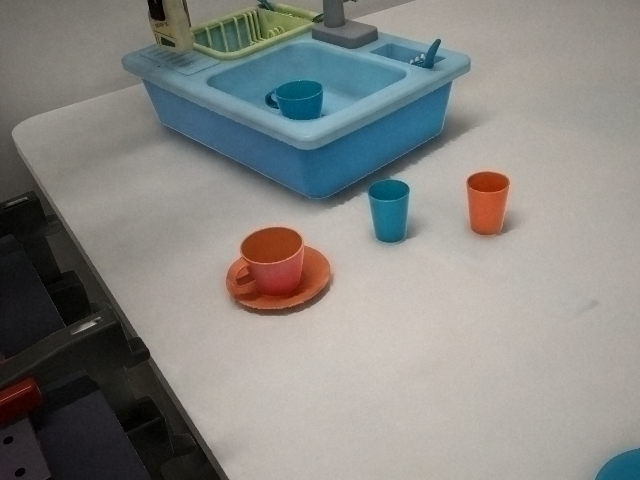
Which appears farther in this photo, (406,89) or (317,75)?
(317,75)

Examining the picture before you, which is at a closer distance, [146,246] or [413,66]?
[146,246]

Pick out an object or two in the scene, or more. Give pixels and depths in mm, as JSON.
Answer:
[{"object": "cream toy soap bottle", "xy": [175, 39], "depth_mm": 855}, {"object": "grey toy faucet", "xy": [325, 31], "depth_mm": 899}, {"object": "orange cup", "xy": [274, 275], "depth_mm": 621}, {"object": "blue cup", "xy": [292, 93], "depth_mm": 866}, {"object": "blue toy sink", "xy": [357, 104], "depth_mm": 745}]

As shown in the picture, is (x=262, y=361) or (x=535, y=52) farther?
(x=535, y=52)

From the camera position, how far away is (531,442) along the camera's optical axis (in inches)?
19.30

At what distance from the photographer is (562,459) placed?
0.477m

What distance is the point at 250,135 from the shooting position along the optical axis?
0.793m

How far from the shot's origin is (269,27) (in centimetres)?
103.3

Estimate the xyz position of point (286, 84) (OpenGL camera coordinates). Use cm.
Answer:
(-4.1, 19.0, -85.8)

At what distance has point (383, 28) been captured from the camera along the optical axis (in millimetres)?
1220

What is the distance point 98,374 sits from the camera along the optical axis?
1.355 feet

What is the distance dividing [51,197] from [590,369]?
62.9 centimetres

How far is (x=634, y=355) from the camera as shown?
547 mm

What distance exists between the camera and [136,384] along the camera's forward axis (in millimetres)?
1403

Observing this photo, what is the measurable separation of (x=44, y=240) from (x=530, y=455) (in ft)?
1.317

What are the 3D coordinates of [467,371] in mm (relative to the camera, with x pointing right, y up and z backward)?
(115, -103, -550)

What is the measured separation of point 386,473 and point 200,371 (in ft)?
0.595

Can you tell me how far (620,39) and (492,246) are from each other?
1.910 ft
